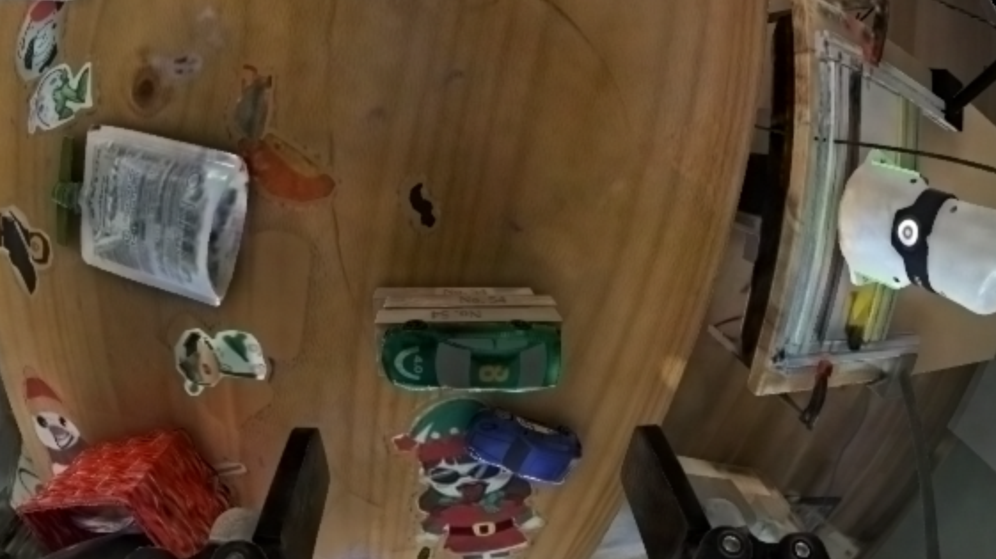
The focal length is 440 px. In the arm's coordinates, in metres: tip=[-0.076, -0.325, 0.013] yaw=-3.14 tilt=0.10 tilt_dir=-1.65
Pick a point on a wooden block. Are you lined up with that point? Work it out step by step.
Wooden block: pixel (419, 300)
Going straight down, the gripper lands at: (468, 363)
Gap right in the picture ~ -0.019 m
Gap up in the picture ~ 0.010 m
Picture right, in the arm's axes = (cos(yaw), sin(yaw)) = (cos(-3.14), sin(-3.14)) = (-1.000, -0.002)
Picture up, in the arm's axes = (-sin(yaw), cos(yaw)) = (0.002, -1.000)
Move = gap right * picture right + gap up * picture up = -0.019 * (-1.000, -0.002) + 0.010 * (0.002, -1.000) = (0.019, -0.010) m
Goal = tip + move = (-0.076, -0.325) + (0.019, -0.010) = (-0.057, -0.335) m
Length of the move = sqrt(0.019**2 + (-0.010)**2) = 0.021 m
Lined up (within 0.02 m)? 0.021 >= 0.02, so no
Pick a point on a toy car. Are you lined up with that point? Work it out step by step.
Toy car: pixel (533, 354)
Going straight down, the gripper lands at: (468, 363)
Gap right in the picture ~ 0.024 m
Gap up in the picture ~ 0.003 m
Picture right, in the arm's axes = (cos(yaw), sin(yaw)) = (cos(-3.14), sin(-3.14)) = (-1.000, -0.002)
Picture up, in the arm's axes = (-sin(yaw), cos(yaw)) = (0.002, -1.000)
Move = gap right * picture right + gap up * picture up = 0.024 * (-1.000, -0.002) + 0.003 * (0.002, -1.000) = (-0.024, -0.003) m
Goal = tip + move = (-0.076, -0.325) + (-0.024, -0.003) = (-0.100, -0.328) m
Length of the move = sqrt((-0.024)**2 + (-0.003)**2) = 0.024 m
Lined up (within 0.02 m)? 0.024 >= 0.02, so no
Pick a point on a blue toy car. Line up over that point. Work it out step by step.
Blue toy car: pixel (519, 435)
Going straight down, the gripper lands at: (468, 363)
Gap right in the picture ~ 0.032 m
Gap up in the picture ~ -0.067 m
Picture right, in the arm's axes = (cos(yaw), sin(yaw)) = (cos(-3.14), sin(-3.14)) = (-1.000, -0.002)
Picture up, in the arm's axes = (-sin(yaw), cos(yaw)) = (0.002, -1.000)
Move = gap right * picture right + gap up * picture up = 0.032 * (-1.000, -0.002) + (-0.067) * (0.002, -1.000) = (-0.032, 0.067) m
Goal = tip + move = (-0.076, -0.325) + (-0.032, 0.067) = (-0.108, -0.258) m
Length of the move = sqrt((-0.032)**2 + 0.067**2) = 0.074 m
Lined up to begin with (within 0.02 m)? 0.074 >= 0.02, so no
